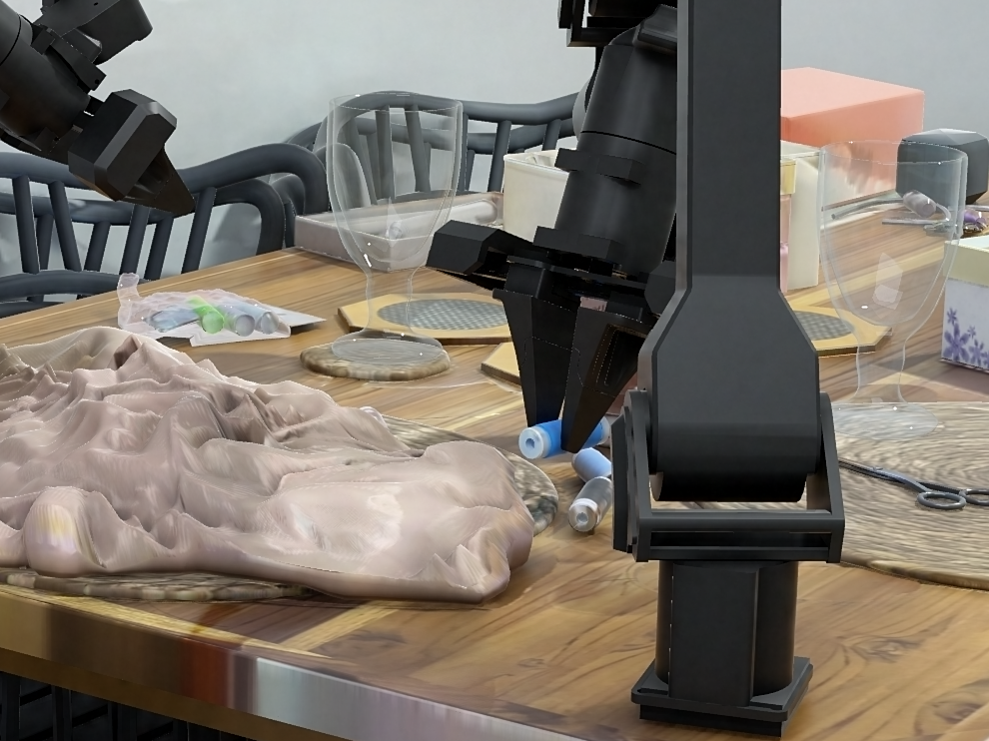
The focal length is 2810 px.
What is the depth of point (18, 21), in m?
1.668
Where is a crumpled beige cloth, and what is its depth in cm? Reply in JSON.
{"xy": [430, 522], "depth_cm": 131.3}
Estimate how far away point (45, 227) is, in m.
2.123
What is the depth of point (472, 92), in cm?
270.6
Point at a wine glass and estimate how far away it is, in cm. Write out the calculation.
Location: (403, 152)
Edge pixels: (394, 93), (394, 364)
Apparent size = 364 - 93 = 271 px
True size ~ 17.5 cm
Distance from the camera = focal length * true size / apparent size = 2810 * 17.5 / 271 = 181.5 cm
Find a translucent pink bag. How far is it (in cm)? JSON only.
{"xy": [248, 315], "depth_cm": 180.4}
